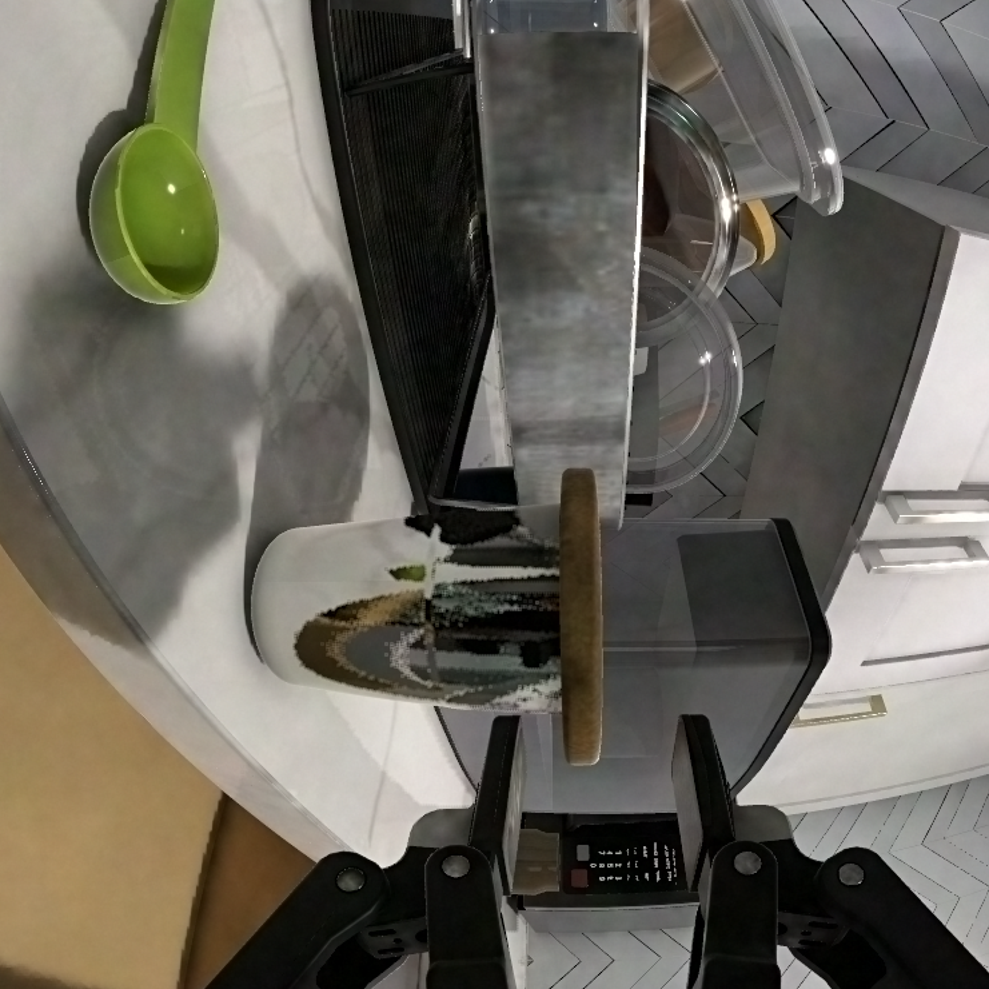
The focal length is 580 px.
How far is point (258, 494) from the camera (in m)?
0.17
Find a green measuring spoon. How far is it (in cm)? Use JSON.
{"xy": [175, 248], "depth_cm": 10.7}
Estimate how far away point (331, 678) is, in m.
0.16
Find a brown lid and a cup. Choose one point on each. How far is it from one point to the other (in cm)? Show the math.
Brown lid: pixel (583, 721), depth ~ 14.6 cm
Cup: pixel (373, 610), depth ~ 15.2 cm
Difference across the image ~ 6.4 cm
Depth difference = 15.2 - 14.6 = 0.6 cm
Distance = sqrt(difference across the image**2 + depth difference**2) = sqrt(6.4**2 + 0.6**2) = 6.4 cm
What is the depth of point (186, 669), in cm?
12.4
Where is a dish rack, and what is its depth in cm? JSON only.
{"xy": [571, 96], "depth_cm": 17.6}
